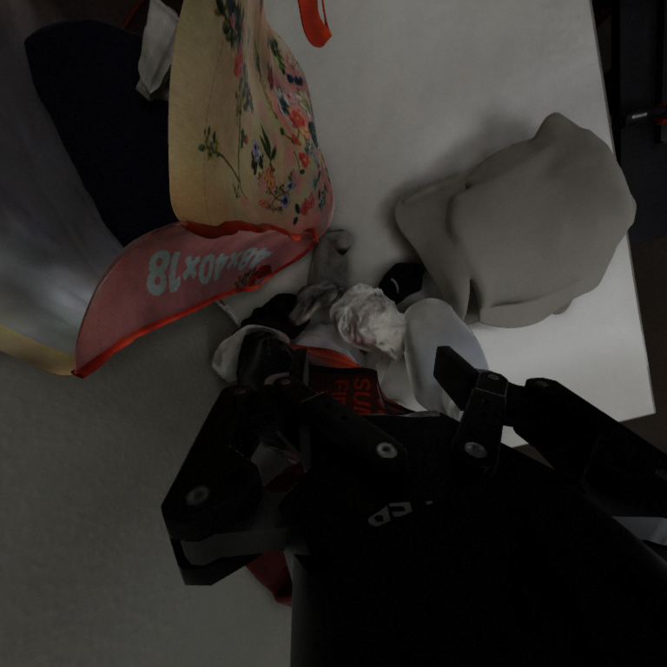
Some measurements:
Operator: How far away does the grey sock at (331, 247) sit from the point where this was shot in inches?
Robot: Roughly 19.8in
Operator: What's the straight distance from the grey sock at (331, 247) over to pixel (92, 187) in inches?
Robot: Roughly 13.8in
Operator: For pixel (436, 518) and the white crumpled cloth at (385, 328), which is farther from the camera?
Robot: The white crumpled cloth at (385, 328)
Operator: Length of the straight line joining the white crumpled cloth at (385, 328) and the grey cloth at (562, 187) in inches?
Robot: Roughly 12.3in
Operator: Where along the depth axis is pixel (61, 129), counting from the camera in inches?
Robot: Roughly 12.9in
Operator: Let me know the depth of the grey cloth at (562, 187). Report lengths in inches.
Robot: Roughly 14.4in
